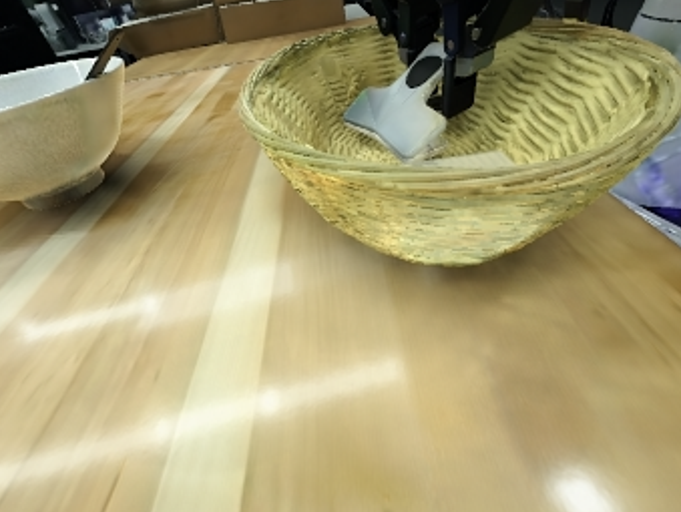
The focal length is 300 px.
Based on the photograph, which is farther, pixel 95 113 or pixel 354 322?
pixel 95 113

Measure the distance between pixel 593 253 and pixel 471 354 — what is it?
0.08 meters

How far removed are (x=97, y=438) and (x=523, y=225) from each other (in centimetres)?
15.1

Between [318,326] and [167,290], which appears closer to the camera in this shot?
[318,326]

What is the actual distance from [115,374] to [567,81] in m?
0.24

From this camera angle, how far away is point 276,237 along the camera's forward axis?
164mm

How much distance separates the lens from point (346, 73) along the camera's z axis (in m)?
0.24

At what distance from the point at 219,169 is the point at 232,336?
0.16 metres

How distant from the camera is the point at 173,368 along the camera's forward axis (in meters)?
0.11

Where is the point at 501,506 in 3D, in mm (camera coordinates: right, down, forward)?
(40, 64, 80)

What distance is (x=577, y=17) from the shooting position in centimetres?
49.5

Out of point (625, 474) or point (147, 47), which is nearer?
point (625, 474)

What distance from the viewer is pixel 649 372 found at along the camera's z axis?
0.335 feet

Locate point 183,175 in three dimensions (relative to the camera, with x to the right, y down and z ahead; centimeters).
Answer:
(-12.8, -6.4, 22.9)

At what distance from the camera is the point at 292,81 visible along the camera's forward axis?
0.21 metres

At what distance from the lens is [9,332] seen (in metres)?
0.13

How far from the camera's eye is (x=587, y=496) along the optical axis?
0.265 feet
